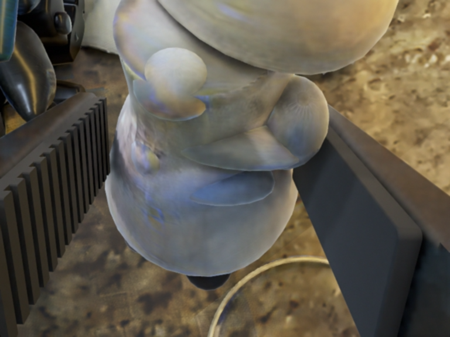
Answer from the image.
Question: Find how much the cream cable is above or below the end effector axis, per the wrist camera.
Answer: 123 millimetres down.

Question: Tell me the distance from the viewpoint to the cream cable.
Answer: Around 217 millimetres.

